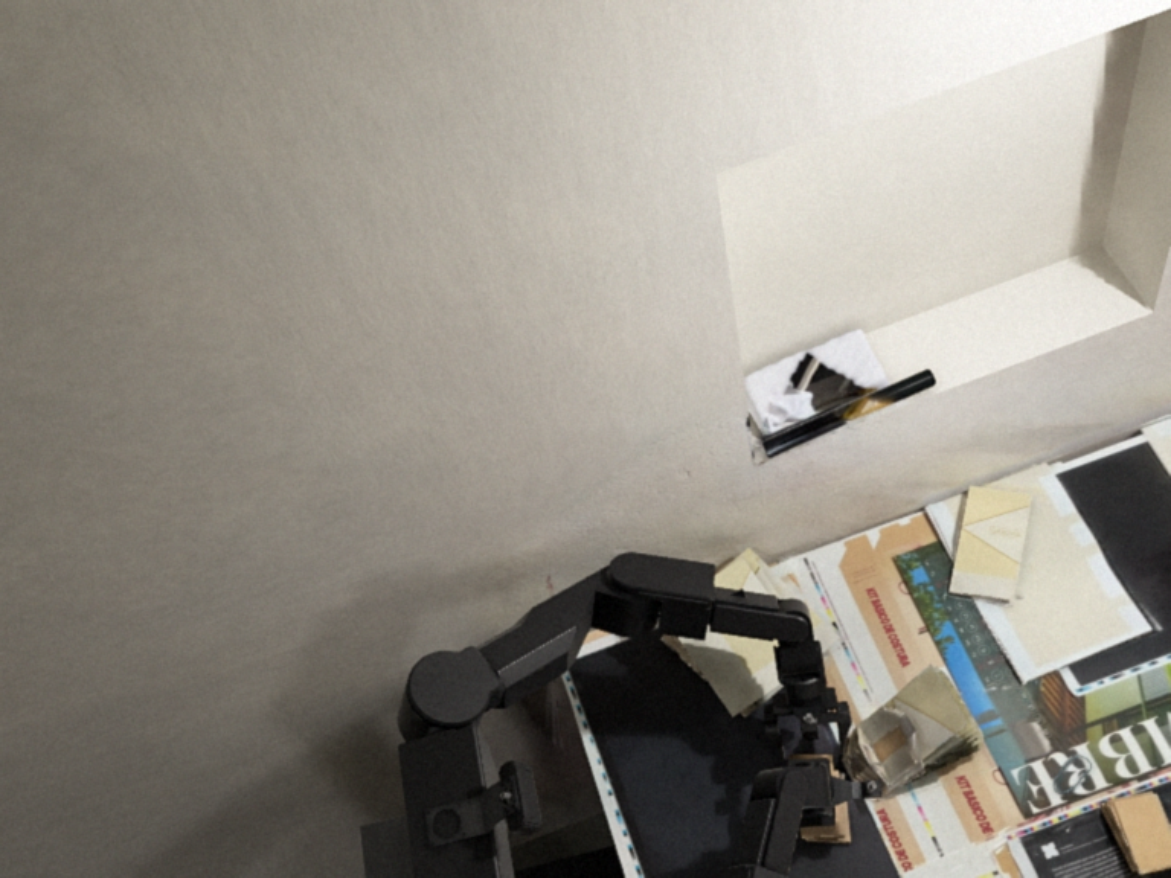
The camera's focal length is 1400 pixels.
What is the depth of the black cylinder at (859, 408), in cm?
226.6
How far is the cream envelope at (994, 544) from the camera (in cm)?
236.3
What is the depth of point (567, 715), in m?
2.779
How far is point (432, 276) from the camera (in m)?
1.707
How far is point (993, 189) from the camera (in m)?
2.171
